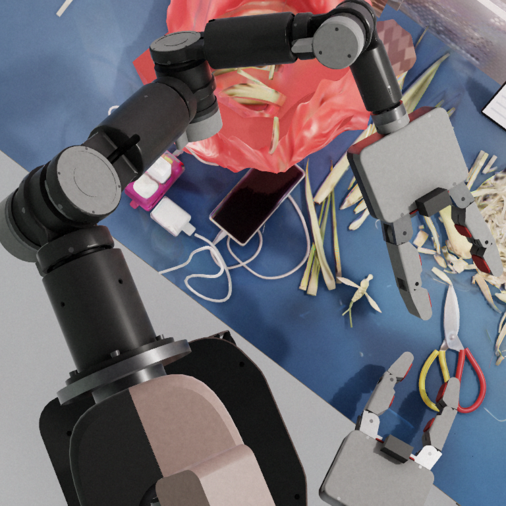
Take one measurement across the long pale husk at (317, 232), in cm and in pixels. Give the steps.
True span ~ 20.0 cm
Opposite edges: (305, 175), (329, 289)
Span in pixels = sqrt((329 - 305)**2 + (289 - 175)**2) = 116 px
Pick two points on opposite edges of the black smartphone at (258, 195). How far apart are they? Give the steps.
True span ~ 7.9 cm
Opposite edges: (239, 180), (275, 210)
Span in pixels = sqrt((275 - 239)**2 + (210 - 180)**2) = 47 px
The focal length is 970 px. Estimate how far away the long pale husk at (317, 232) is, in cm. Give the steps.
Depth = focal length * true span / span in pixels = 970 * 20.0 / 116 = 167.2 cm
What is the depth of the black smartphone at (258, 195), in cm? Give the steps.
Depth = focal length * true span / span in pixels = 970 * 7.9 / 47 = 163.0 cm
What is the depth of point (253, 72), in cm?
169.7
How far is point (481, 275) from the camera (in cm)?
165.6
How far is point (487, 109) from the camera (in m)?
1.69
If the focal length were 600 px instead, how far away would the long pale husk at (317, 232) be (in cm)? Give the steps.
Depth = focal length * true span / span in pixels = 600 * 20.0 / 116 = 103.4 cm
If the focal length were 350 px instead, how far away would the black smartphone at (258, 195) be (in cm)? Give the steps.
Depth = focal length * true span / span in pixels = 350 * 7.9 / 47 = 58.8 cm
